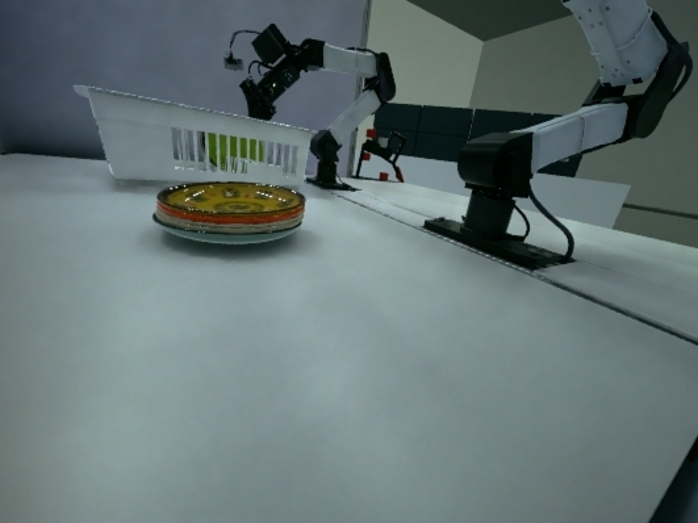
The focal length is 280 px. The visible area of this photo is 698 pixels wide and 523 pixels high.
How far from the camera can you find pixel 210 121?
55.7 centimetres

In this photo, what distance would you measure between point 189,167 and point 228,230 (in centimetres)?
66.8

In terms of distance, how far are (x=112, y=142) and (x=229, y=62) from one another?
1.235 ft

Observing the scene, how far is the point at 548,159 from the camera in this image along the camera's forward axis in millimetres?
378

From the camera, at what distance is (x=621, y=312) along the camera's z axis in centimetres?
24.5

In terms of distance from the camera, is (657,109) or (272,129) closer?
(657,109)

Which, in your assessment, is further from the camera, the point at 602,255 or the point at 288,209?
the point at 602,255

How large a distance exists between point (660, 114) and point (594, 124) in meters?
0.12

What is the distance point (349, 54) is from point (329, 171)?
32.1 cm

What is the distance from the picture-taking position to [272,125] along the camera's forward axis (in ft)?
2.06

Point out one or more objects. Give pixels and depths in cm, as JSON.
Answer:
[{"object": "white dish rack", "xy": [150, 157], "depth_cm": 52.6}, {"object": "grey blue plate", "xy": [216, 237], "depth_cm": 26.3}, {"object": "mustard yellow plate", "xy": [229, 206], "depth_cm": 33.5}]

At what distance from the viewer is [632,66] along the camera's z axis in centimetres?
37.7

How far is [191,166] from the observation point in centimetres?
80.2

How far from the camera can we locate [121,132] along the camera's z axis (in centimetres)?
49.0

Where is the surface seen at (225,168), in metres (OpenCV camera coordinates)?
(-0.328, -0.249, 0.772)

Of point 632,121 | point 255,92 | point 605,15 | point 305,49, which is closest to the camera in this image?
point 605,15

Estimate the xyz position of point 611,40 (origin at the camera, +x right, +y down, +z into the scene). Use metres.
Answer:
(0.361, -0.302, 0.359)

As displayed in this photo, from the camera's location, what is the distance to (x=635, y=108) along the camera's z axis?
0.39 metres
